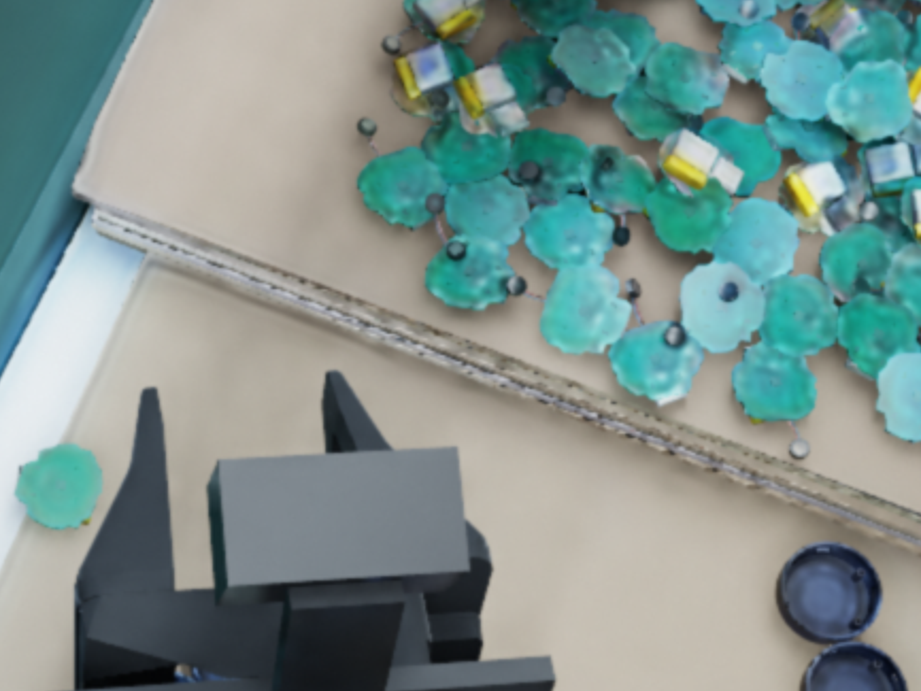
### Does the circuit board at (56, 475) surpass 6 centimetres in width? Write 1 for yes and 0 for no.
0

